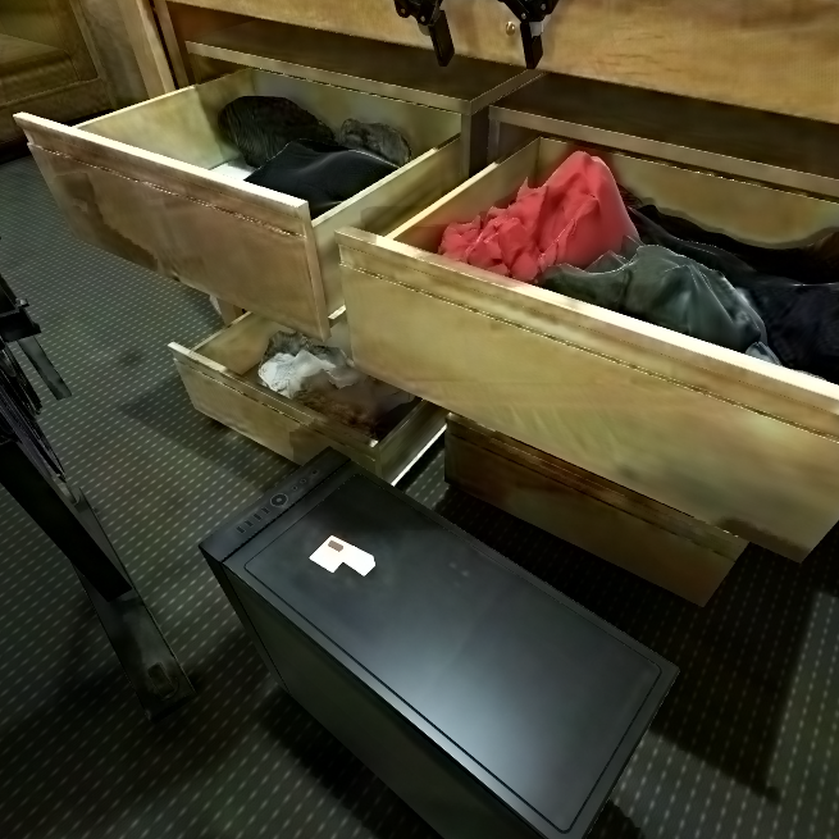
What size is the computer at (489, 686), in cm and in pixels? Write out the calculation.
Actual size ≈ 53.8 cm
Opposite edges: (274, 486), (609, 797)
Apparent size = √((609 - 274)² + (797 - 486)²) = 457 px
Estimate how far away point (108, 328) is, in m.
1.809
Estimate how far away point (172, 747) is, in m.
1.000
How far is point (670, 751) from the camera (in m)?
0.997
